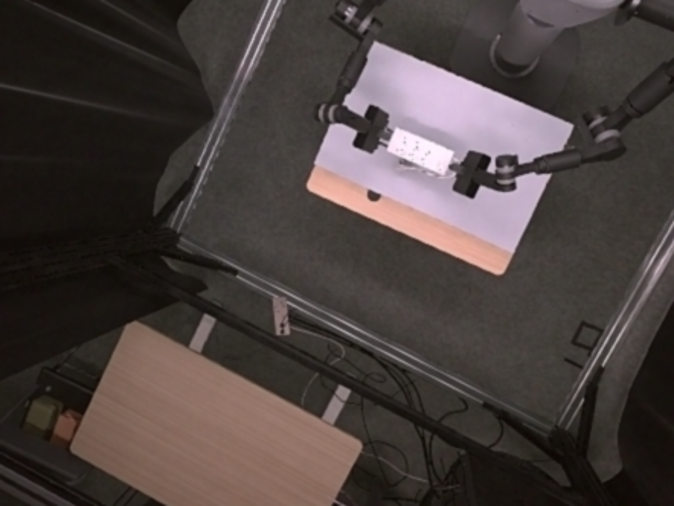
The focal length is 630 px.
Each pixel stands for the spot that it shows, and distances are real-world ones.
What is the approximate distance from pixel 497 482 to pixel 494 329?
0.67 meters

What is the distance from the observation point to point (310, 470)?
7.782 feet

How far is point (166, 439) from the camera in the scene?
2435 mm

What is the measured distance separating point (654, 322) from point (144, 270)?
7.300 feet

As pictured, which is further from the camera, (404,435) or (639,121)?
(404,435)

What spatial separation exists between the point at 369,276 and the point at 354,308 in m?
0.17

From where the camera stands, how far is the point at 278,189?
301.6 cm

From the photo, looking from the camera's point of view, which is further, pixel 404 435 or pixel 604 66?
pixel 404 435

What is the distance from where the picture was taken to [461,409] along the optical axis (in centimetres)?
300.9

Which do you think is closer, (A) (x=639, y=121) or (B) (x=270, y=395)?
(B) (x=270, y=395)

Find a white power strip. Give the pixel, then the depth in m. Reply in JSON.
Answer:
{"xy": [426, 150], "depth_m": 2.139}

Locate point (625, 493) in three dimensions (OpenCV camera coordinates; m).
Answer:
(1.250, 1.039, 2.739)

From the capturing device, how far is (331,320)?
3.03 meters

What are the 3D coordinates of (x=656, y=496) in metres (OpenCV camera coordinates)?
(1.216, 0.926, 2.408)

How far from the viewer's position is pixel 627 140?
2788mm

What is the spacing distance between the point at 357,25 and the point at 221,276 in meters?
1.52

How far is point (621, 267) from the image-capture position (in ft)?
9.34

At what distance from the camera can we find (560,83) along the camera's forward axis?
2758 mm
